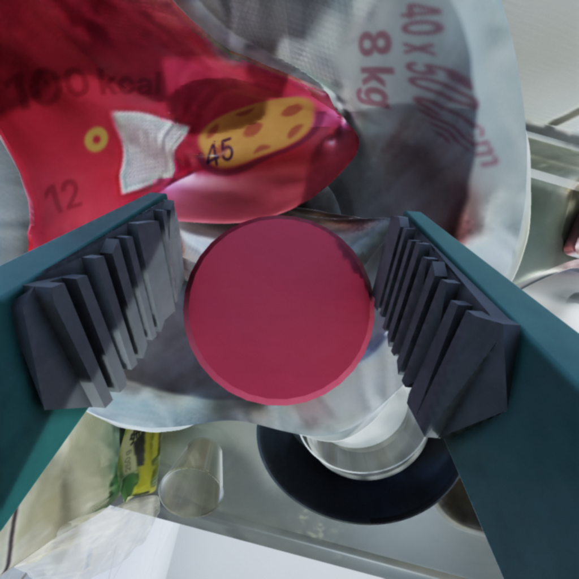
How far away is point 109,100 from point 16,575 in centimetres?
43.6

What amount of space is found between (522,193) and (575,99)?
0.19 m

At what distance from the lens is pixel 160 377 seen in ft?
0.48

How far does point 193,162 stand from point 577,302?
0.56 meters

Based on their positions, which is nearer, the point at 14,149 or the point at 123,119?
the point at 14,149

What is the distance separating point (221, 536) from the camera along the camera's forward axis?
1404 mm

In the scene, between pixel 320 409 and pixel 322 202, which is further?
pixel 322 202

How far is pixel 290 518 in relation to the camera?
362mm

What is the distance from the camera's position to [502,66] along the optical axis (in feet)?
0.33

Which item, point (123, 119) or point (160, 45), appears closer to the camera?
point (160, 45)

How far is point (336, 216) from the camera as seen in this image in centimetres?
18.9

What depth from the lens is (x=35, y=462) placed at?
0.04 meters

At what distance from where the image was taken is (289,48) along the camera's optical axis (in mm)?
162

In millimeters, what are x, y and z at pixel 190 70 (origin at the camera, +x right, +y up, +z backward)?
(-48, 106, -141)

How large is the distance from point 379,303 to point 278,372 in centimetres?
3.1

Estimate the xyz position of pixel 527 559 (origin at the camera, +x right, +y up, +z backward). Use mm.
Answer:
(25, -28, -30)

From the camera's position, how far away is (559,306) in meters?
0.44
